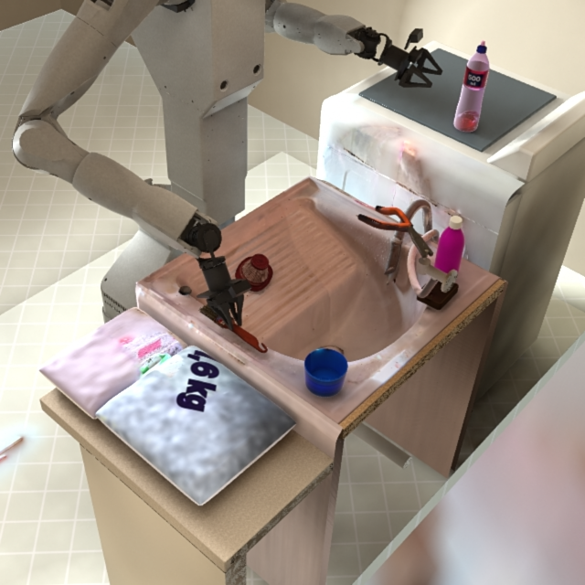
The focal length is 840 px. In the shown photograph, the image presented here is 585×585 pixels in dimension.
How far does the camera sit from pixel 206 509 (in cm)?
172.0

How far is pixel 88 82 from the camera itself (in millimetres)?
1934

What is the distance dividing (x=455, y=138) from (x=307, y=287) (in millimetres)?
594

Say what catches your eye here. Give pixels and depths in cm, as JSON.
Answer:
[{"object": "paintbrush", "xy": [241, 334], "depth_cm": 193.7}, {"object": "red cone filter", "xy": [260, 275], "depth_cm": 216.1}, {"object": "blue tub", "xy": [320, 365], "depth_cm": 189.3}, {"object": "pink plastic bottle", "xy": [473, 106], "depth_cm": 230.5}]

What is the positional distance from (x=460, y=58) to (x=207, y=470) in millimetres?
1637

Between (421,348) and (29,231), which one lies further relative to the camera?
(29,231)

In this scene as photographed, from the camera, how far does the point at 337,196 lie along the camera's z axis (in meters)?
2.39

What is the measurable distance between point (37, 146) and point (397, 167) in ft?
3.26

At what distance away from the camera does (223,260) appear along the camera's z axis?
188.9 cm

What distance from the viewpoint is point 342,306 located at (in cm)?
232.1

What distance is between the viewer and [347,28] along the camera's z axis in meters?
2.35

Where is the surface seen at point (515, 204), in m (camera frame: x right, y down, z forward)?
(0.592, -0.234, 2.231)

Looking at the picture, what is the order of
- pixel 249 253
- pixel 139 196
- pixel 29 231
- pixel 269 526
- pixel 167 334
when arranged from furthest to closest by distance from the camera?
pixel 29 231, pixel 249 253, pixel 167 334, pixel 139 196, pixel 269 526

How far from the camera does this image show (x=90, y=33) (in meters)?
1.87

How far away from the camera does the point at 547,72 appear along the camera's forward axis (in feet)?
10.28

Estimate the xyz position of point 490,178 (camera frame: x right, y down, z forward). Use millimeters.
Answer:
(520, -299, 2211)

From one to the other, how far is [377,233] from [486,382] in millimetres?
882

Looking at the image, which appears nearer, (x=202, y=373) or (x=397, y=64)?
(x=202, y=373)
